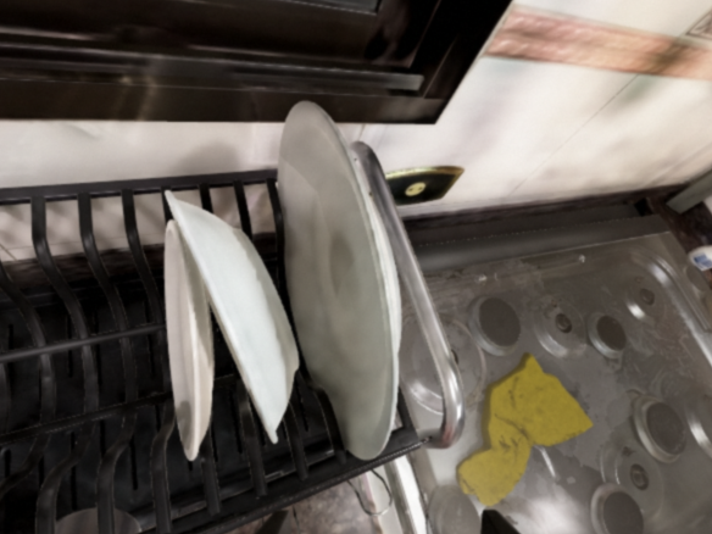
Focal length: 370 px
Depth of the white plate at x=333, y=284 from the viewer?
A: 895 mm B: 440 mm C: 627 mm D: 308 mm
D: 308 mm

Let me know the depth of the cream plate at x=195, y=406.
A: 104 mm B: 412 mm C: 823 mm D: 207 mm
D: 207 mm

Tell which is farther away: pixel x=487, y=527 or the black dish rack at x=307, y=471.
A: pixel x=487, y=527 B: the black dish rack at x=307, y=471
B: the black dish rack at x=307, y=471

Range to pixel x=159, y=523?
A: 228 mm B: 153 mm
A: 228 mm

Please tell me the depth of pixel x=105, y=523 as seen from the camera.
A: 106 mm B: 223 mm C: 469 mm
B: 223 mm

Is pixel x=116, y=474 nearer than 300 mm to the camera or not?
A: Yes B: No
B: No

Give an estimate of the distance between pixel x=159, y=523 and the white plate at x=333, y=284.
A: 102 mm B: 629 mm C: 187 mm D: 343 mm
C: 187 mm

